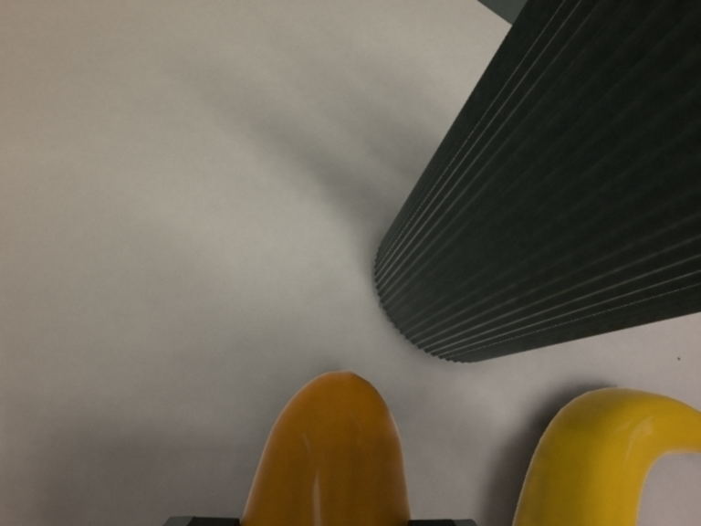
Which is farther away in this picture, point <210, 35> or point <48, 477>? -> point <210, 35>
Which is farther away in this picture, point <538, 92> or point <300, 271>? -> point <300, 271>
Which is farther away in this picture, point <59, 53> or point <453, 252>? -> point <59, 53>
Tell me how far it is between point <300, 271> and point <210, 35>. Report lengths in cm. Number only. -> 20.1
